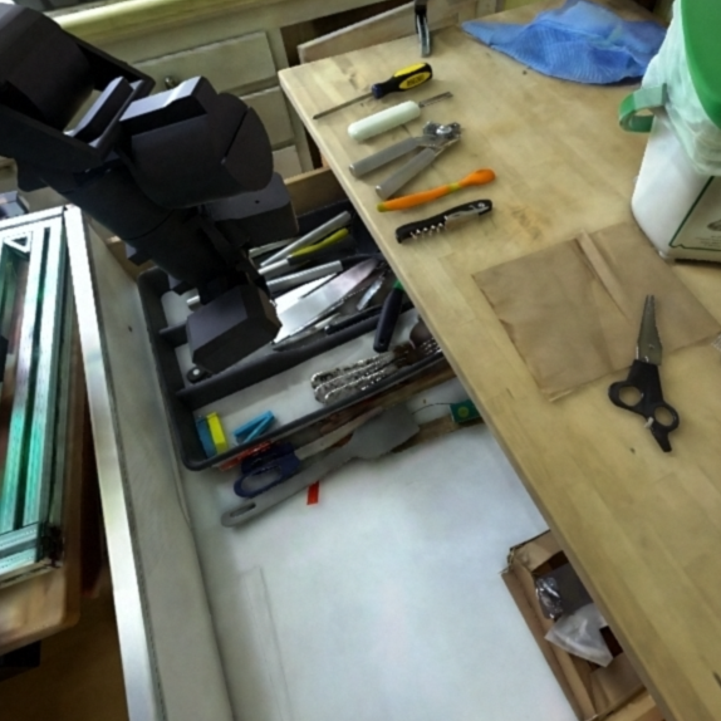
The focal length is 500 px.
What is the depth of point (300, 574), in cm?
56.6
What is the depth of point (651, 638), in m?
0.36
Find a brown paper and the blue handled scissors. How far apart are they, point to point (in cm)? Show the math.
Brown paper: pixel (575, 344), depth: about 50.6 cm
Blue handled scissors: pixel (290, 465), depth: about 62.2 cm
Gap across the image: about 35.5 cm
Depth gap = 62.2 - 50.6 = 11.6 cm
Total distance = sqrt(gap across the image^2 + depth gap^2) = sqrt(35.5^2 + 11.6^2) = 37.3 cm
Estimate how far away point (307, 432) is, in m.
0.66
